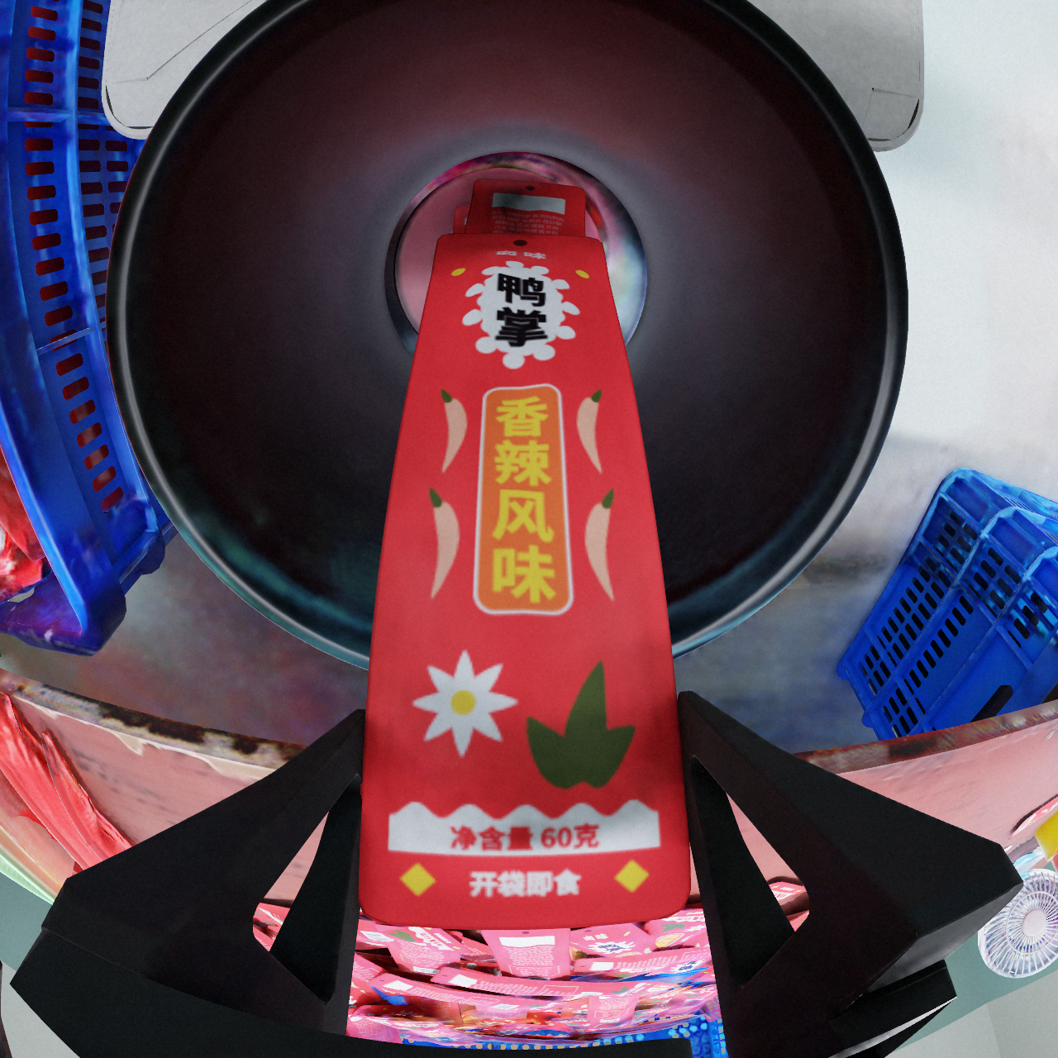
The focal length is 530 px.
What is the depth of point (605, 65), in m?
0.133
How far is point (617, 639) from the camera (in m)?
0.111
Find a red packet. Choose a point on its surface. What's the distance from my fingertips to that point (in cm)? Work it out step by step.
Where the fingertips would meet: pixel (524, 726), depth ≈ 10.9 cm
Red packet: pixel (472, 783), depth ≈ 9.2 cm
Forward = object depth - fingertip depth = 9.2 - 10.9 = -1.7 cm
Right of the fingertips ≈ -1.0 cm
Down from the fingertips ≈ 0.6 cm
Total distance = sqrt(forward^2 + right^2 + down^2) = sqrt((-1.7)^2 + (-1.0)^2 + 0.6^2) = 2.1 cm
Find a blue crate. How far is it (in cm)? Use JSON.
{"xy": [959, 681], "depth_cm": 50.1}
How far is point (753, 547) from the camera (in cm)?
17.8
